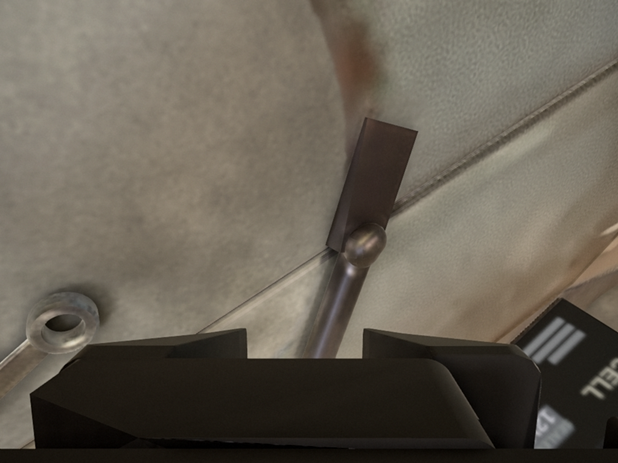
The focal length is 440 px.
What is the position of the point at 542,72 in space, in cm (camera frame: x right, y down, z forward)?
(11.8, -8.1, 22.1)

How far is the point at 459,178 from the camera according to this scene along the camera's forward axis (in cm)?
22.7

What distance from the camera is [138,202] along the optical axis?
0.15 m

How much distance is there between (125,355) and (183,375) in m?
0.01

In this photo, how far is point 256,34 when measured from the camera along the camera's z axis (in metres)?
0.15

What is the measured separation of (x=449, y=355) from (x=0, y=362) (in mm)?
155

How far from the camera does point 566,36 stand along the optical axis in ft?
0.71

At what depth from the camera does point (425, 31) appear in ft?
0.58

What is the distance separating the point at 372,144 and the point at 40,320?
0.14m

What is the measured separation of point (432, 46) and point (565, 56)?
92mm

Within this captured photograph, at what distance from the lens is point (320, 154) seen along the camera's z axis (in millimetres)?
179

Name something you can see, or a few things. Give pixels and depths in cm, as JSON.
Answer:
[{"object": "dark scraper", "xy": [363, 198], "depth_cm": 19.3}, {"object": "combination wrench", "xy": [55, 302], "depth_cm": 14.5}]

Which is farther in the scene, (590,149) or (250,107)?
(590,149)

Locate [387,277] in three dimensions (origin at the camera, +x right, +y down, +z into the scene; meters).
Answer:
(0.042, 0.025, 0.235)

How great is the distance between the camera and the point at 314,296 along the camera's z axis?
0.21 m

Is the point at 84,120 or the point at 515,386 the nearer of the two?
the point at 515,386

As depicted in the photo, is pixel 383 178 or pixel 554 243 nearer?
pixel 383 178

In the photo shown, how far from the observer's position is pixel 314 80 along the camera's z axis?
0.535ft
